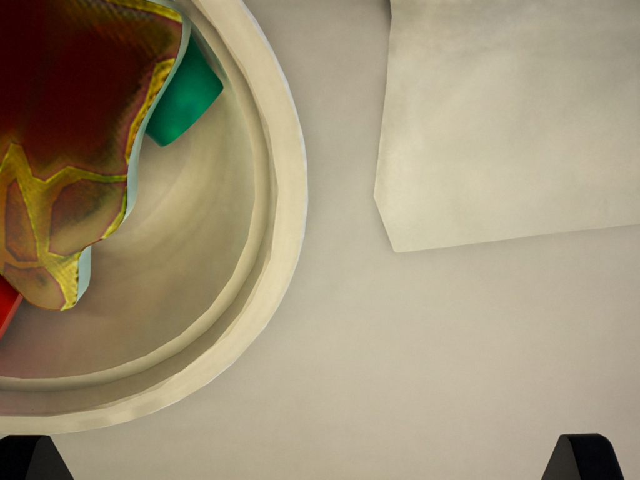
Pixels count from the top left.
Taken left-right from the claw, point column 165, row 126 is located 3.8 cm left.
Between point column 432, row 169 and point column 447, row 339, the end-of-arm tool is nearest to point column 432, row 169.
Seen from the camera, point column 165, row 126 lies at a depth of 17.9 cm.
